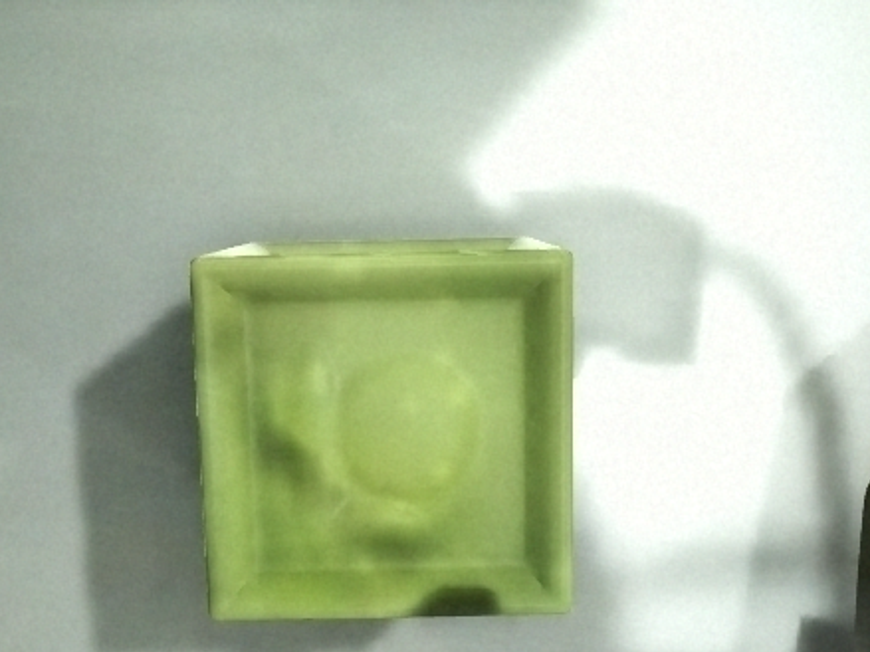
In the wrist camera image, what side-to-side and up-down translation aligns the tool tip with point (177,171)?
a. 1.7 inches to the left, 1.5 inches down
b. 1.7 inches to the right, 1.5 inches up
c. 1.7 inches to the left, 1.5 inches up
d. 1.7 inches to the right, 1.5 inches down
c
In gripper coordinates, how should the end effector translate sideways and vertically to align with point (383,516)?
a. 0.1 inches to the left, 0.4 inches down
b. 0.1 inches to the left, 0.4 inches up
a
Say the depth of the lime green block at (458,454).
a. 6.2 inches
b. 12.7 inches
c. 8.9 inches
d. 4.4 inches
a
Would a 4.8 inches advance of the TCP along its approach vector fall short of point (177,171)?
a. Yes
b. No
b
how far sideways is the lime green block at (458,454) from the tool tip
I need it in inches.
0.3 inches to the right.
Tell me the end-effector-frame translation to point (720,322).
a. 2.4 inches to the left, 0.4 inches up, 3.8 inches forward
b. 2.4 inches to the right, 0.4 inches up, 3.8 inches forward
b
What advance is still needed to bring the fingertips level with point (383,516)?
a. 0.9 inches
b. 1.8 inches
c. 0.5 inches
b
